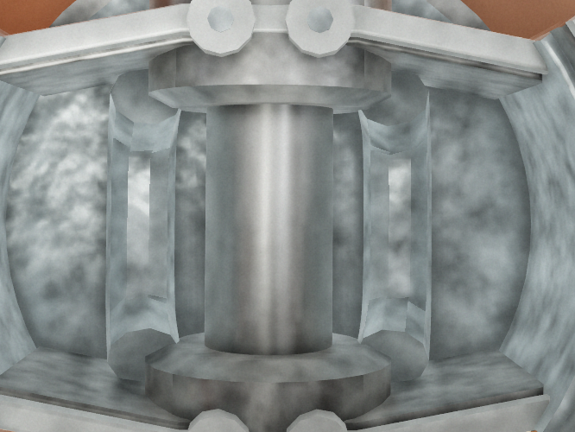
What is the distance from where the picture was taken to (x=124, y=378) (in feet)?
0.25

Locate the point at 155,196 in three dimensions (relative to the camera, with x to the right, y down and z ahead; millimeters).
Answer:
(-11, -2, 78)

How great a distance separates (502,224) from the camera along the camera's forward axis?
0.08m

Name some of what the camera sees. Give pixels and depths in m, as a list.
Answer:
- silver metal piston (270, 250): 0.070 m

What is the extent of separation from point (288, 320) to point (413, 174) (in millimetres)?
16

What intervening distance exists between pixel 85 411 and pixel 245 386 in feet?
0.04

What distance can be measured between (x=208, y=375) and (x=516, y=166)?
0.107 feet

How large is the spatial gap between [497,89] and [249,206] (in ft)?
0.07

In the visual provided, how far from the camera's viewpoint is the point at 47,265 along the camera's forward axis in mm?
81

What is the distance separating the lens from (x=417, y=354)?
75mm

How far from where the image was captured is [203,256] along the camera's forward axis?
8.2 cm

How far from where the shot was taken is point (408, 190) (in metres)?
0.08

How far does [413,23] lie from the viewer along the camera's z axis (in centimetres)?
6.5

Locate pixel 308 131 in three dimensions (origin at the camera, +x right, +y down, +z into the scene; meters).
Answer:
(0.002, -0.006, 0.071)

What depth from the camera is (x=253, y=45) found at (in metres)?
0.07
